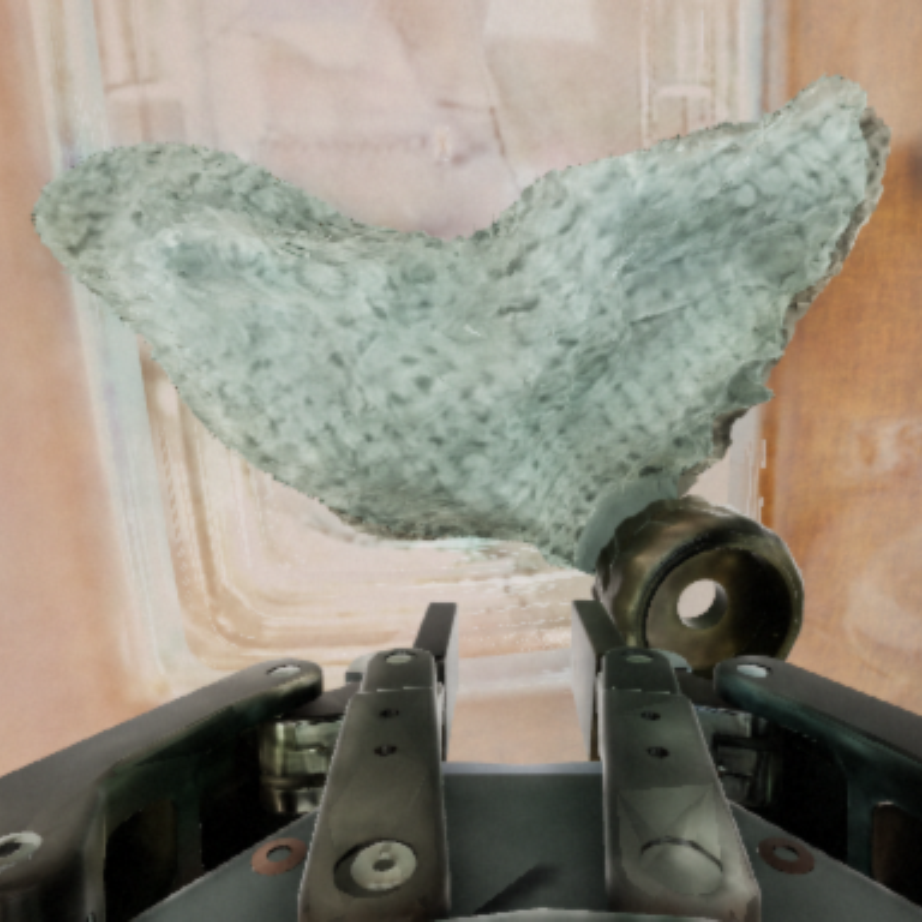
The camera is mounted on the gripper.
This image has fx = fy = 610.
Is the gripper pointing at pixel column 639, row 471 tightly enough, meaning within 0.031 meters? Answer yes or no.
No
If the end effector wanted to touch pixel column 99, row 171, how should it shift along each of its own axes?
0.105 meters left / 0.117 meters up / 0.010 meters forward
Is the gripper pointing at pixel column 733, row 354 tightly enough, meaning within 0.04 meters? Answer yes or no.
No
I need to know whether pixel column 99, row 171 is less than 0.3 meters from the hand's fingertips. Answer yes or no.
Yes
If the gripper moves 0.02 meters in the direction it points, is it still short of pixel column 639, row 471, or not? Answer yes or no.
Yes
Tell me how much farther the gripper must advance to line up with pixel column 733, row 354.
~0.011 meters
